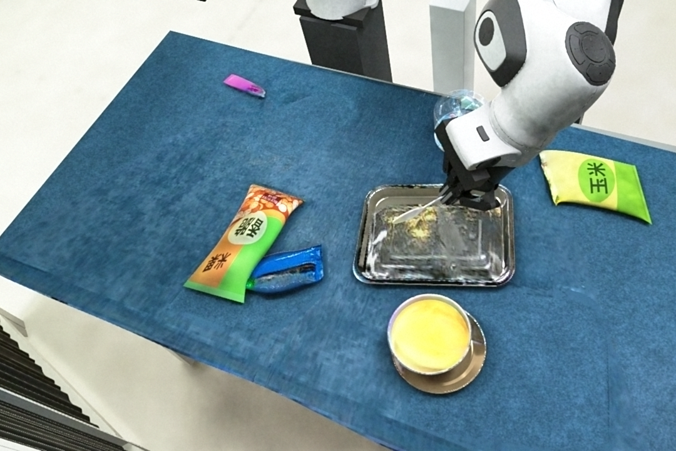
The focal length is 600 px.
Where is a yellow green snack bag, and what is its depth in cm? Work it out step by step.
Position in the image: (570, 178)
Endpoints: (544, 174), (643, 194)
Size in the image = √((643 − 544)² + (194 − 174)²) = 101 px
True size ≈ 16.3 cm
Distance from the camera = focal length × true size / size in the image = 600 × 16.3 / 101 = 96.8 cm
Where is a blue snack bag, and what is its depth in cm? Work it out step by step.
Position in the image: (295, 270)
Endpoints: (247, 278), (322, 264)
Size in the image = √((322 − 247)² + (278 − 264)²) = 76 px
True size ≈ 12.6 cm
Distance from the camera = focal length × true size / size in the image = 600 × 12.6 / 76 = 99.5 cm
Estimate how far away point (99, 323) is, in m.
1.816
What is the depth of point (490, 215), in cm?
102.0
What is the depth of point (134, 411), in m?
1.665
